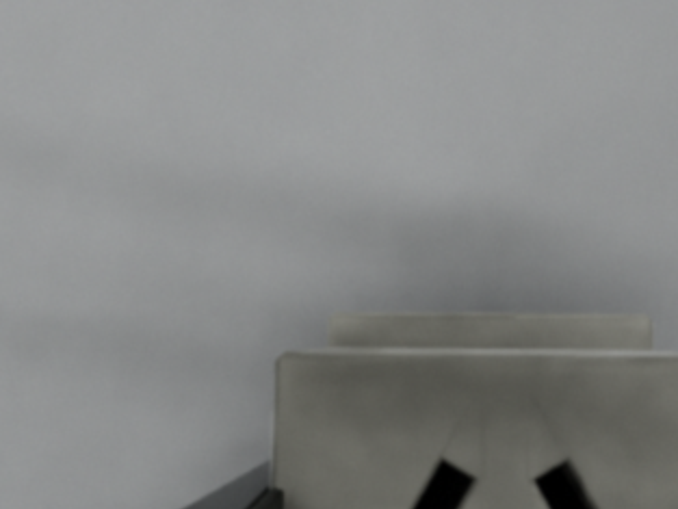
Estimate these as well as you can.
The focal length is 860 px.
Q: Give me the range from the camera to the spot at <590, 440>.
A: 8.1 centimetres
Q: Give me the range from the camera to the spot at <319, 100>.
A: 15.5 centimetres
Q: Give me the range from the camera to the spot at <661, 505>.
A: 8.0 centimetres
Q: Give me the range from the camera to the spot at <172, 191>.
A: 15.7 centimetres
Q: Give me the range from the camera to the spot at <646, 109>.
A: 14.9 centimetres
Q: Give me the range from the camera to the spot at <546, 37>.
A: 15.1 centimetres
